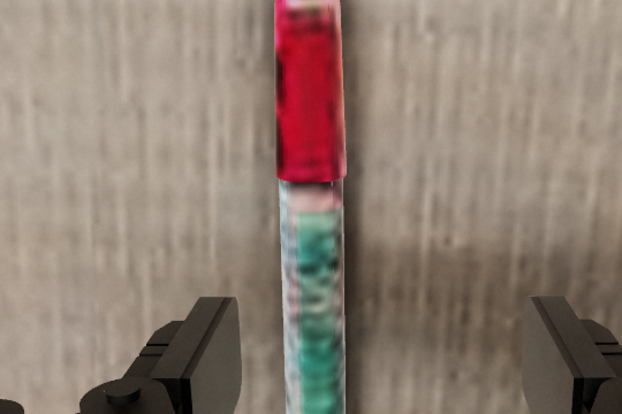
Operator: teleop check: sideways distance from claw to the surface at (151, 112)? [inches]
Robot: About 2.3 in to the left.
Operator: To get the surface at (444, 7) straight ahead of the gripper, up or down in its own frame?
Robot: It's up.
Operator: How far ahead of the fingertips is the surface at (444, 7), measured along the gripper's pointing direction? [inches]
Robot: Around 2.0 in forward.
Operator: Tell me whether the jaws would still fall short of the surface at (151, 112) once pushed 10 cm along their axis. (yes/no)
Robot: No
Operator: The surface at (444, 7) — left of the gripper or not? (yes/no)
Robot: No
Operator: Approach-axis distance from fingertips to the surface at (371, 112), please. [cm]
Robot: About 5.0 cm.
